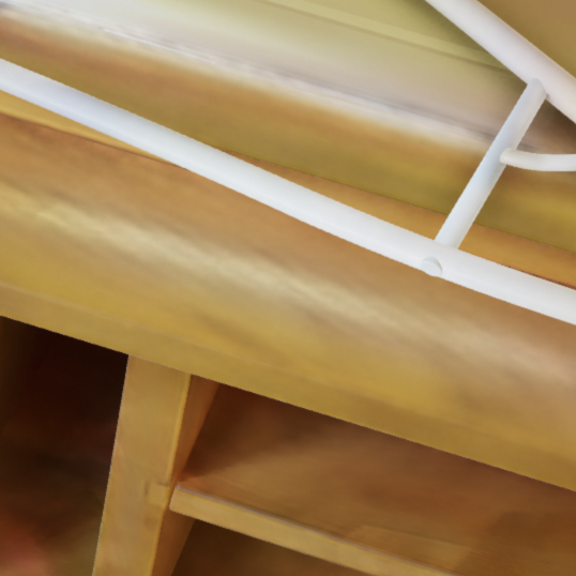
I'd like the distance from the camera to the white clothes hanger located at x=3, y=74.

35.9 centimeters.

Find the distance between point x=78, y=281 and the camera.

41.2 centimeters.

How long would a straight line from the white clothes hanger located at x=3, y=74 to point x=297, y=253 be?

8.5 centimeters.

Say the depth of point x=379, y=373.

40.6 centimeters.

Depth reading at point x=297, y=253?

41.3 centimeters.

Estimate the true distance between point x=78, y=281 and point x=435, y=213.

8.0 centimeters.

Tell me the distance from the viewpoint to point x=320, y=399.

40.7 centimeters.

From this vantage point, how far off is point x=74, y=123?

41.3 centimeters.

